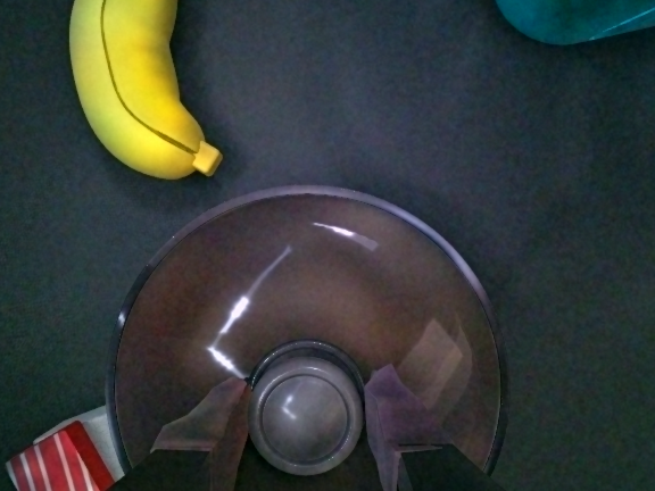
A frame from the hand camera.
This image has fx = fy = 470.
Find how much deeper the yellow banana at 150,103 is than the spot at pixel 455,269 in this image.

That's about 3.0 cm.

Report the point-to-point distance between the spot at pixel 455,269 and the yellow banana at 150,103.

They're about 11.9 cm apart.

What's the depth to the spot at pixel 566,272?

19.8 cm from the camera.

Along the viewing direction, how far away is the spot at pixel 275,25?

Around 19.8 cm.

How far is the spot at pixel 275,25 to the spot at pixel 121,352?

14.5 cm or so.

